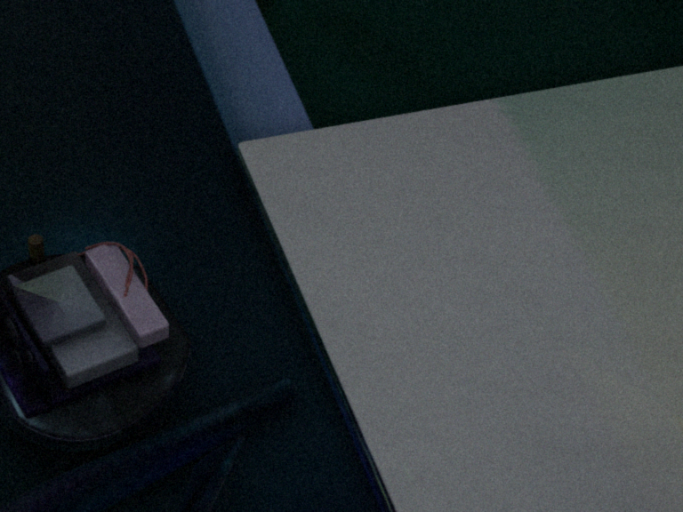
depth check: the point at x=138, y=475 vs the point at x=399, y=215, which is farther the point at x=399, y=215
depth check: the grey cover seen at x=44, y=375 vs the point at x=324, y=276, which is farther the point at x=324, y=276
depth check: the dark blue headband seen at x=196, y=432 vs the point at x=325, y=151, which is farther the point at x=325, y=151
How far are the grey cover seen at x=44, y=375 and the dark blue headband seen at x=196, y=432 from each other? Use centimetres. roughly 7.1 cm
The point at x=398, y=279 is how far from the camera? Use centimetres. roughly 77.0 cm
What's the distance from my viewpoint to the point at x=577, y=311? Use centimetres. roughly 76.5 cm
